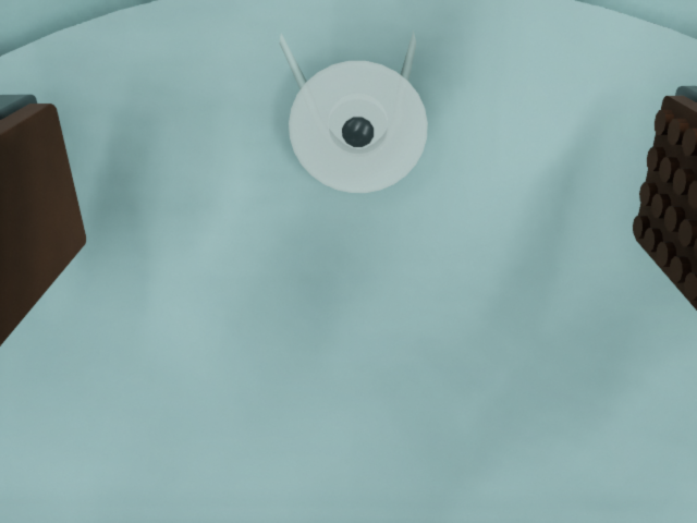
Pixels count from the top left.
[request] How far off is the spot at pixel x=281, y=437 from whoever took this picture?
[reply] Approximately 16.2 cm.
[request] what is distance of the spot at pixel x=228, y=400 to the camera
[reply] Approximately 15.7 cm.
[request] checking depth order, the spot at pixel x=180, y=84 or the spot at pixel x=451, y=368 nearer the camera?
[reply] The spot at pixel x=180, y=84.
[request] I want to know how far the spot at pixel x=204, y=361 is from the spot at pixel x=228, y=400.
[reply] Approximately 1.3 cm.
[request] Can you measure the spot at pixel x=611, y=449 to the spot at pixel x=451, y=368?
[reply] Approximately 4.9 cm.
